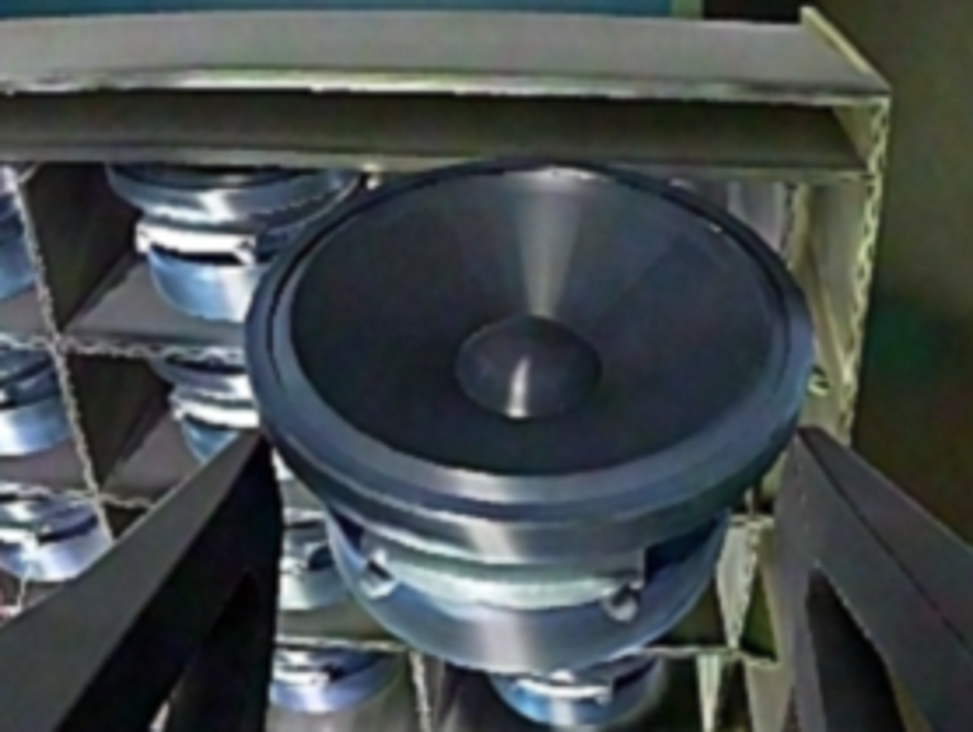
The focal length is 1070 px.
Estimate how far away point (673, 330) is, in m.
0.114
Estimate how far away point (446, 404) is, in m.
0.107
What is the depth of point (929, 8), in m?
0.971
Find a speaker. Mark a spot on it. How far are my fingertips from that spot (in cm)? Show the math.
Where the fingertips would meet: pixel (530, 476), depth ≈ 11.0 cm
Speaker: pixel (561, 520), depth ≈ 8.6 cm
Ahead = object depth - fingertip depth = 8.6 - 11.0 = -2.4 cm
Right of the fingertips ≈ 0.2 cm
Down from the fingertips ≈ -0.2 cm
Distance = √(ahead² + right² + down²) = √((-2.4)² + 0.2² + (-0.2)²) = 2.4 cm
